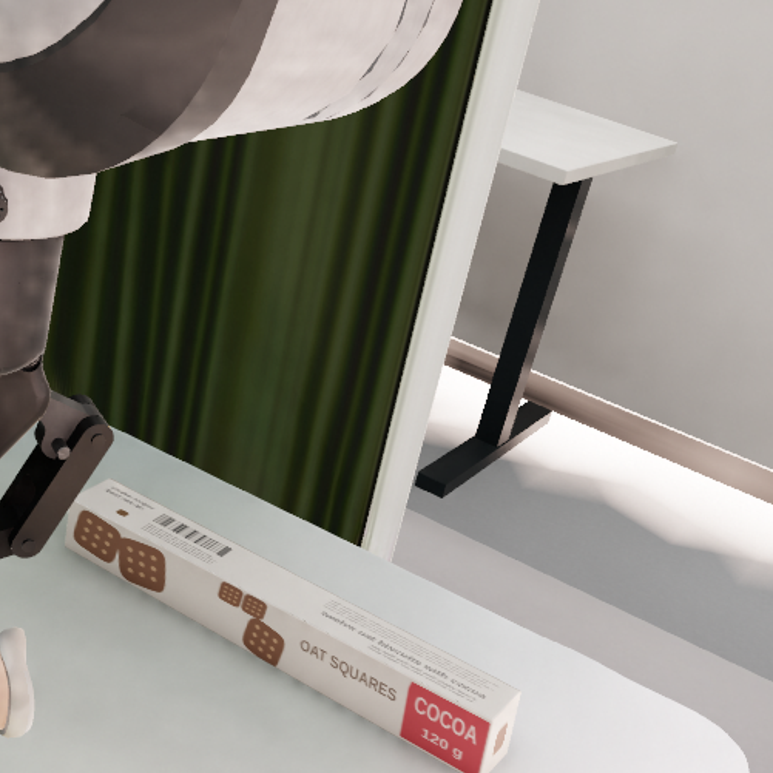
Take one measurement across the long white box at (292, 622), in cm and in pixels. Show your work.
Real size ≈ 5.5 cm
Edges: (269, 663), (314, 584)
Size in pixels = √((314 − 269)² + (663 − 584)²) = 91 px
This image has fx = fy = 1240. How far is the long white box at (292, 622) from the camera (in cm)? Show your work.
Distance = focal length × real size ÷ size in pixels = 1240 × 5.5 ÷ 91 = 74.9 cm
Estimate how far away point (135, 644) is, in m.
0.743
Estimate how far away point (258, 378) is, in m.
1.233
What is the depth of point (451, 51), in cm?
113.5
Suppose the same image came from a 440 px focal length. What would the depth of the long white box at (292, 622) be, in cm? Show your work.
Distance = focal length × real size ÷ size in pixels = 440 × 5.5 ÷ 91 = 26.6 cm
